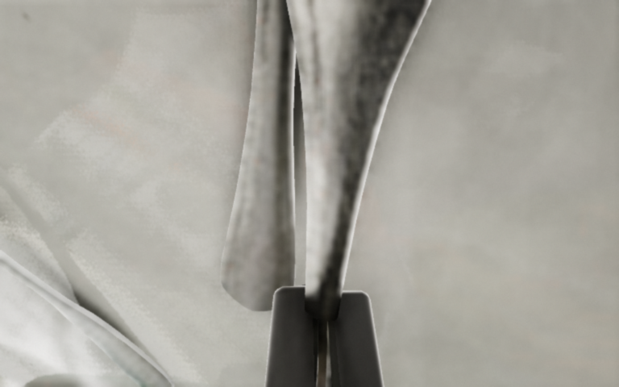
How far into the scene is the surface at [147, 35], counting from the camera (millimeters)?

I'd estimate 107 millimeters.

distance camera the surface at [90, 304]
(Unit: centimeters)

Approximately 19.1 centimeters.

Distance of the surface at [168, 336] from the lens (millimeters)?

The depth is 189 millimeters.

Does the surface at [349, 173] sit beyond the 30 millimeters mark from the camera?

yes

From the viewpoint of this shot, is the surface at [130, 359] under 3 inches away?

no

